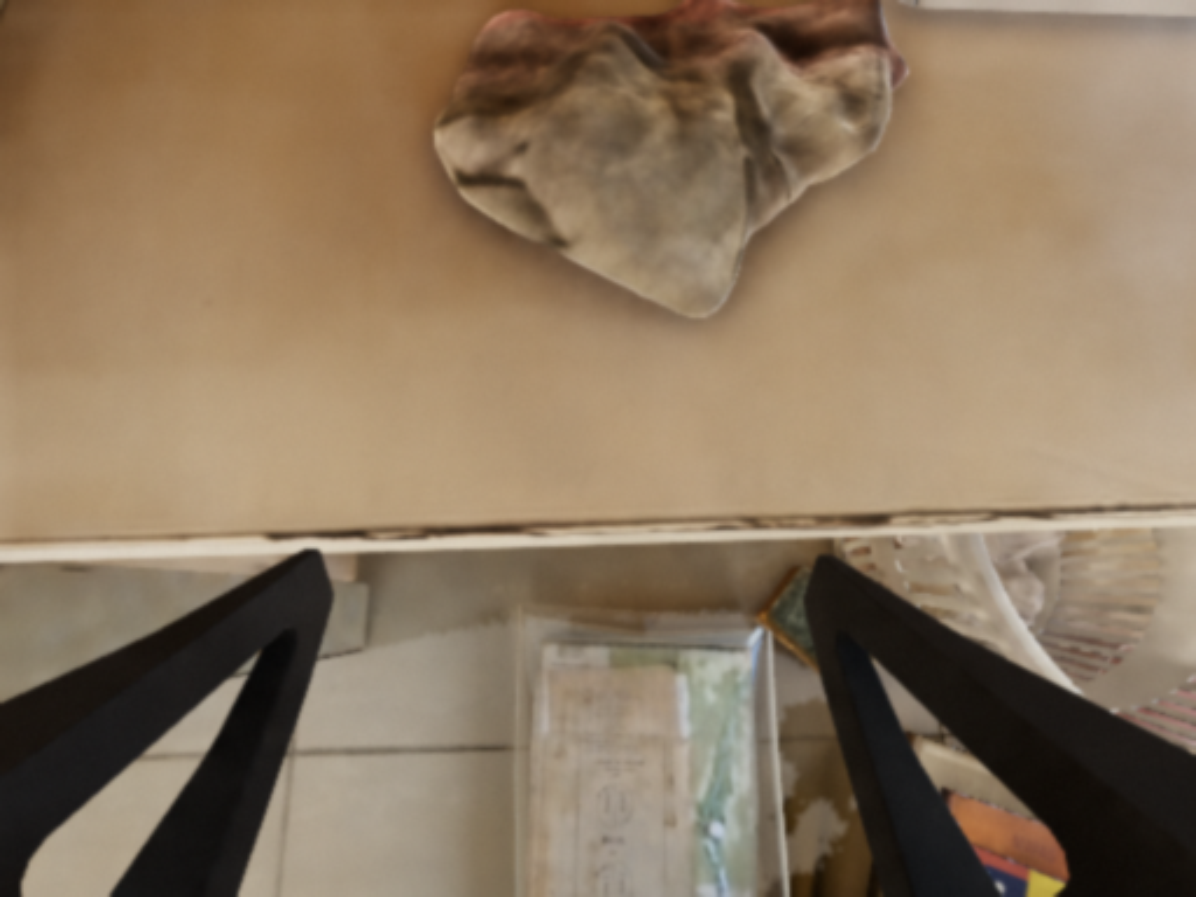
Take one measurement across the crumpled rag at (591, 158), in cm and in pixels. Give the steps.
Physical size ≈ 15.2 cm
Endpoints: (442, 158), (859, 158)
Size in pixels = 859 − 442 = 417 px
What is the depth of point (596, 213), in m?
0.171
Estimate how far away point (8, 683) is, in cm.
22.6
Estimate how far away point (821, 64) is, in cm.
20.9
